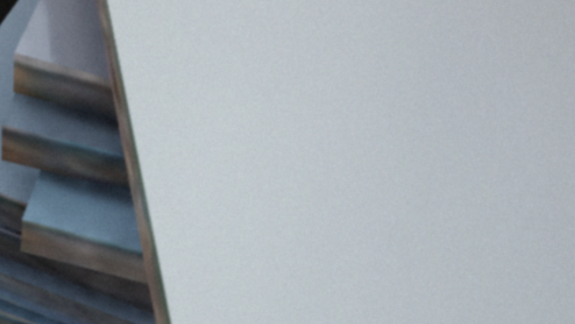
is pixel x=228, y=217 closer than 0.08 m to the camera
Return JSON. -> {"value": false}
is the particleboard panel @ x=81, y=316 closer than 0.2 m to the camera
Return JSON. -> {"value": false}
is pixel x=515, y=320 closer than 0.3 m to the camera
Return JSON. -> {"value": true}
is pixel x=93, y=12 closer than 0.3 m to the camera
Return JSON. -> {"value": true}
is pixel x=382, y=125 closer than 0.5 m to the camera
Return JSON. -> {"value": true}
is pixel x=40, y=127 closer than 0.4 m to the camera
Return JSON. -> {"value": true}
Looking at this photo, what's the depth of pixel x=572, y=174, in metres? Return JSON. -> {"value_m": 0.215}
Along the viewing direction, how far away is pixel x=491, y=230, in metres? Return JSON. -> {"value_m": 0.202}
